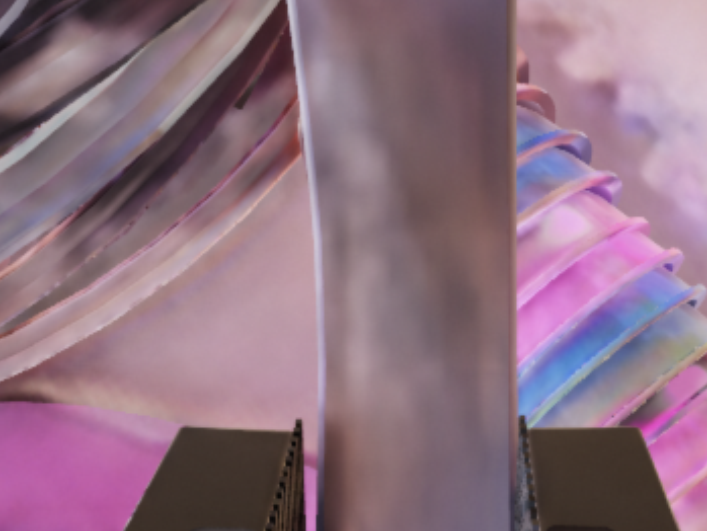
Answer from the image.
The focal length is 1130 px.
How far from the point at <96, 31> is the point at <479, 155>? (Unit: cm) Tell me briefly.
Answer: Best guess: 12.5 centimetres.
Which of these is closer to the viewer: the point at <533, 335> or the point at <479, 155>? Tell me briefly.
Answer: Looks like the point at <479, 155>.
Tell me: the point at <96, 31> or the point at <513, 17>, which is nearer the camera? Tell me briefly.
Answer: The nearer one is the point at <513, 17>.
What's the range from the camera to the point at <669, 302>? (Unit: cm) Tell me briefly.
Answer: Maybe 22.5 centimetres.
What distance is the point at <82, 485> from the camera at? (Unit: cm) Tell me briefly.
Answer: Its depth is about 26.7 centimetres.
